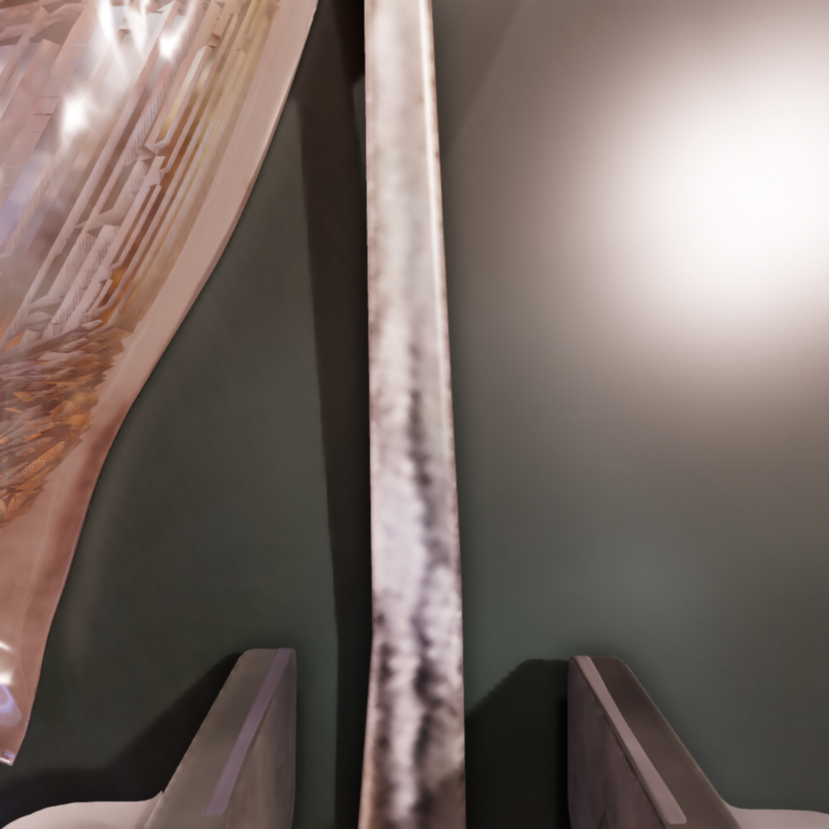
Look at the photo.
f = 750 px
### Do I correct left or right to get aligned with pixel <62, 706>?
left

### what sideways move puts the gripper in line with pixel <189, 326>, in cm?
3.1 centimeters left

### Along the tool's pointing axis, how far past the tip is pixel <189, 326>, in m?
0.010 meters

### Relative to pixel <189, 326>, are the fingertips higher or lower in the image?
lower

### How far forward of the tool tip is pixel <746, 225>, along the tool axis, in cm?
1.1 centimeters

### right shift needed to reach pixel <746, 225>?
yes

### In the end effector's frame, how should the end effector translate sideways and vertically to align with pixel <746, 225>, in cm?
4.1 centimeters right, 6.3 centimeters up

